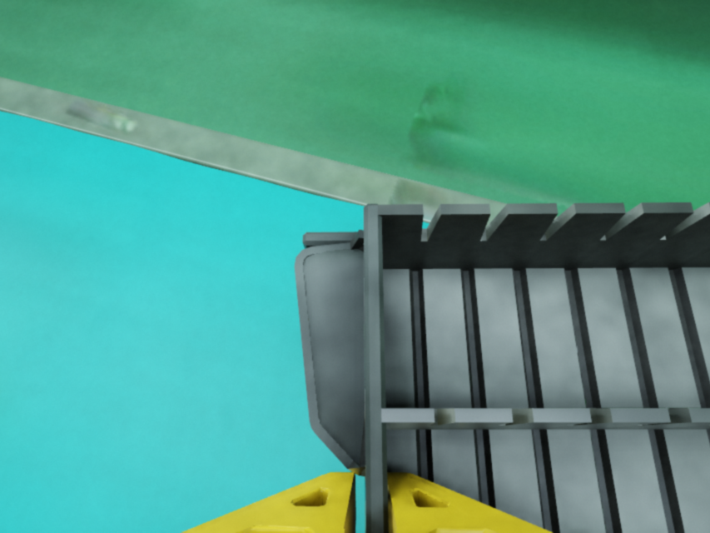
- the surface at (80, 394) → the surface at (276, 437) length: 4.6 inches
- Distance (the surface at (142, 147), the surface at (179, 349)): 6.0 inches
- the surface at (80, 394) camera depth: 10.4 inches
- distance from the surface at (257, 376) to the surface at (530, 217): 8.2 inches
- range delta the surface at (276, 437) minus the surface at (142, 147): -2.9 inches
